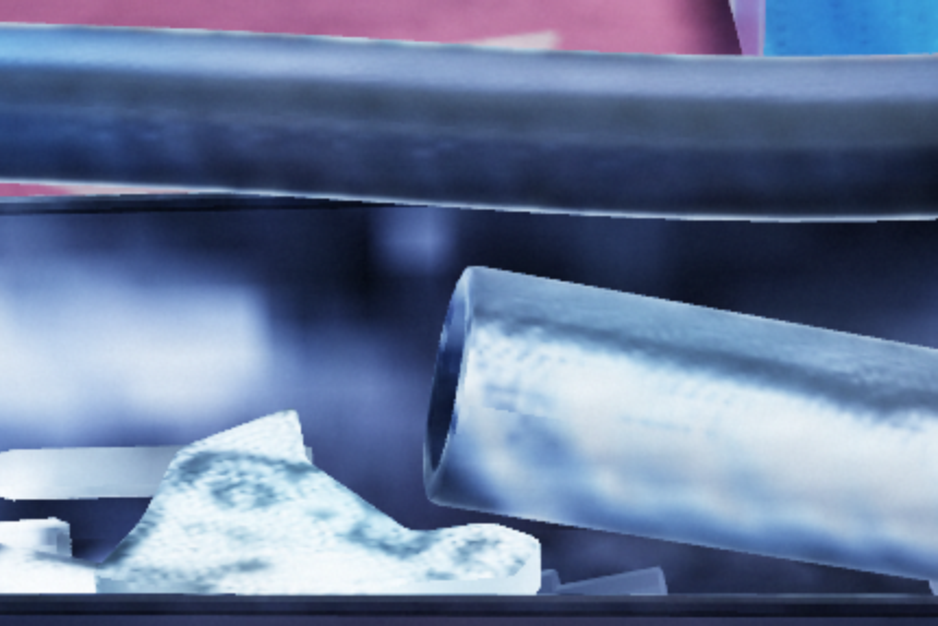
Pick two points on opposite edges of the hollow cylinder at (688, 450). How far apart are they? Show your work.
Physical span ≈ 3.0 cm
Edge pixels: (675, 540), (711, 308)
Span in pixels = √((711 − 675)² + (540 − 308)²) = 235 px
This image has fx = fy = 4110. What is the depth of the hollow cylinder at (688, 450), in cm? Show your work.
Distance from the camera = focal length × physical span ÷ span in pixels = 4110 × 3.0 ÷ 235 = 52.5 cm
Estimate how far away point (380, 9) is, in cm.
85.7
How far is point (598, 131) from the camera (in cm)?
45.6
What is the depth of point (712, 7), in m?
0.852
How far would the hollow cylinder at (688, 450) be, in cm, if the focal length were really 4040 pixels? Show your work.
Distance from the camera = focal length × physical span ÷ span in pixels = 4040 × 3.0 ÷ 235 = 51.6 cm
